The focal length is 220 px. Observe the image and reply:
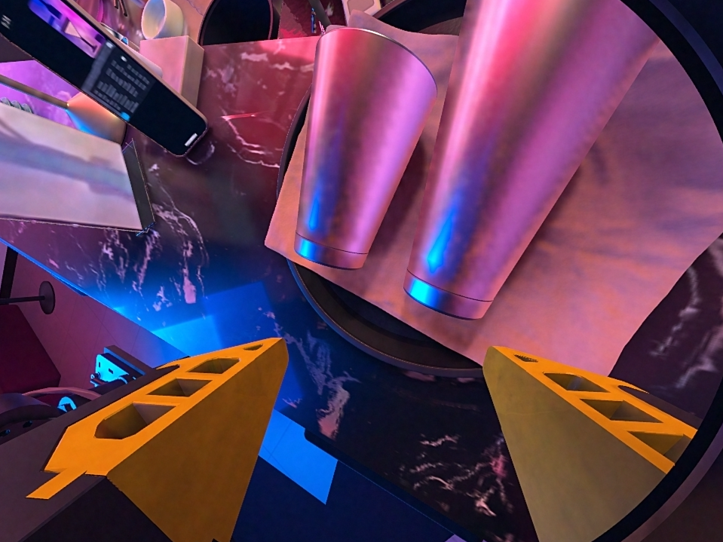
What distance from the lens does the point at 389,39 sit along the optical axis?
0.120 metres

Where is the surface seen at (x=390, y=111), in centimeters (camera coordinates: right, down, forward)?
(1.8, -9.4, 13.4)

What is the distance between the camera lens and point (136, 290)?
0.375 meters

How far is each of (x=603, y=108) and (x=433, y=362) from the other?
182 millimetres

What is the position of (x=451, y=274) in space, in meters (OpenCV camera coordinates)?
(0.052, 0.002, 0.128)

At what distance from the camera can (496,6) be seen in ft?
0.327

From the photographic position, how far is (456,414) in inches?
7.65

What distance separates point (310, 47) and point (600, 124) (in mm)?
274

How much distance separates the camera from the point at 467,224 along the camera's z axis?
4.65 inches

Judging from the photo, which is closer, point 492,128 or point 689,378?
point 492,128

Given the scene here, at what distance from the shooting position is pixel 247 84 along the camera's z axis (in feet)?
0.905

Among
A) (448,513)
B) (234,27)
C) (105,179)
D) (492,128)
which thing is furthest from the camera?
(234,27)

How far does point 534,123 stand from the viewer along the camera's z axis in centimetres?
9.8

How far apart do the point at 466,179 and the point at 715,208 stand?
0.137 meters

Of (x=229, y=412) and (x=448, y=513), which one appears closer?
(x=229, y=412)

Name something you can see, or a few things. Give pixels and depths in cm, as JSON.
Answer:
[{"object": "smaller silver shaker tin", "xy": [373, 110], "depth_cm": 13.2}, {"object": "wider silver shaker tin", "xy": [519, 102], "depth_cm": 9.8}, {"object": "black phone", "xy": [133, 93], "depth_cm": 25.9}, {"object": "menu stand", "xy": [38, 170], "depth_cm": 27.9}]

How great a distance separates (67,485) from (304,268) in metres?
0.208

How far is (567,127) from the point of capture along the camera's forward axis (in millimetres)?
97
